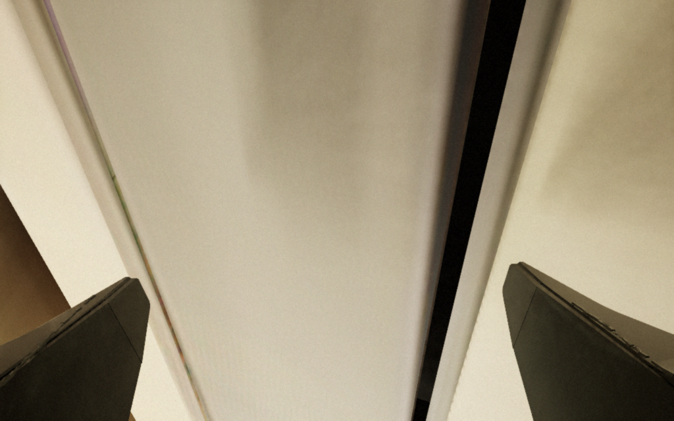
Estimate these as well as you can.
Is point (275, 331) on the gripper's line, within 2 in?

no

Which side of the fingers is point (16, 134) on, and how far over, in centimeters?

left 10.3 cm

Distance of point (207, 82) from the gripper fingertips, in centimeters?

approximately 5.8 cm

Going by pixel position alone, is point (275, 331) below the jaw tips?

yes

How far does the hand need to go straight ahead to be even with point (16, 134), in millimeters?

approximately 83 mm

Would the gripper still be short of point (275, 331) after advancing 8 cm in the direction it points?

no

